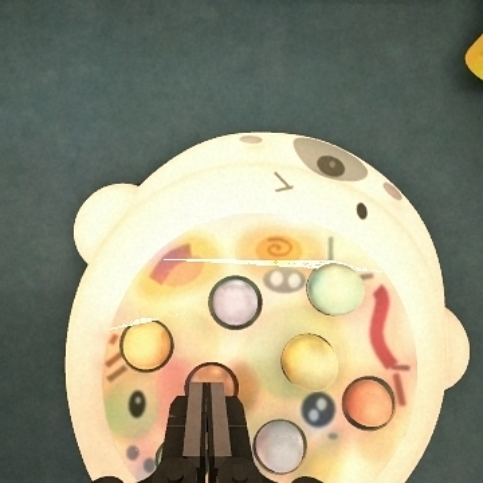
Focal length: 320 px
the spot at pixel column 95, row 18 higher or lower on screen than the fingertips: higher
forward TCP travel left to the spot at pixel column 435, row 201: 90 millimetres
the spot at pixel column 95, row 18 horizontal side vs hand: left
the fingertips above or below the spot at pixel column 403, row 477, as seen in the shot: above
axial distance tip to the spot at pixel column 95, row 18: 114 millimetres
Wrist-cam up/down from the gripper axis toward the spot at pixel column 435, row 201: up
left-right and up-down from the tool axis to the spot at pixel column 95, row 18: 68 millimetres left / 186 millimetres up
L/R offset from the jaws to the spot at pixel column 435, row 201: 141 millimetres right
